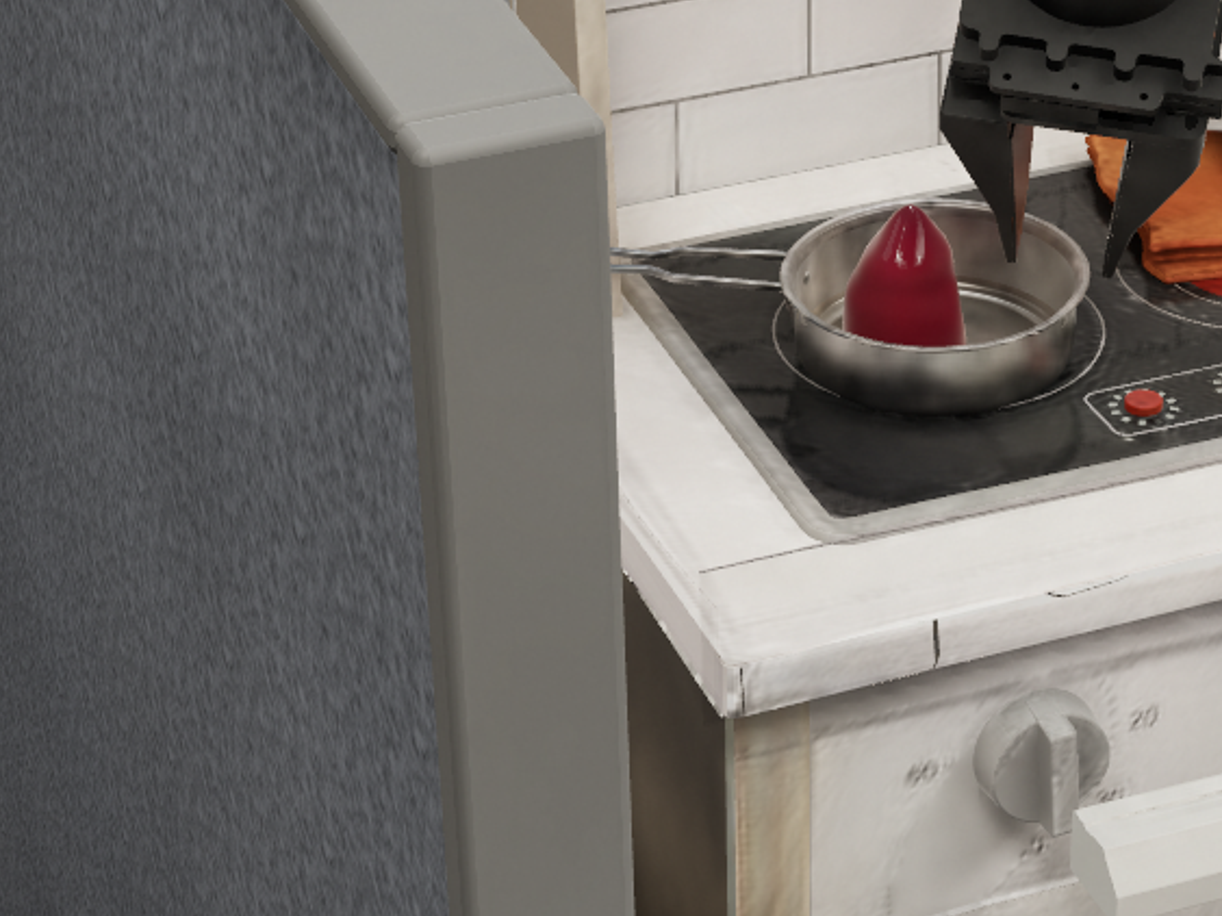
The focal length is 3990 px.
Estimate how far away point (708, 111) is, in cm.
137.1
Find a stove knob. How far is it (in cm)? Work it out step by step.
Location: (1021, 752)
Endpoints: (1006, 813), (1077, 696)
Span in the image = √((1077 − 1006)² + (813 − 696)²) = 137 px
True span ≈ 4.1 cm
Distance = focal length × true span / span in the image = 3990 × 4.1 / 137 = 119.4 cm
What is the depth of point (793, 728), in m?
1.17
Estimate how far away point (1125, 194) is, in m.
1.20
